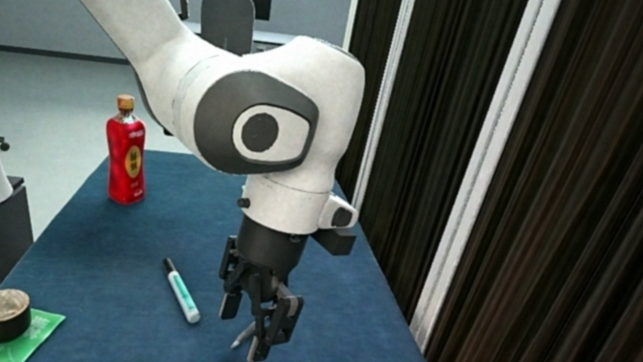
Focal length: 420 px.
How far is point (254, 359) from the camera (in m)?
0.469
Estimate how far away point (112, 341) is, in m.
0.545
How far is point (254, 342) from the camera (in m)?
0.463
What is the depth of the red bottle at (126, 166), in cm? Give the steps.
True span ≈ 18.7 cm
Edge pixels: (126, 112), (126, 204)
Span in the image = 204 − 112 = 92 px
Distance from the camera = focal length × true span / span in the image = 420 × 18.7 / 92 = 85.4 cm
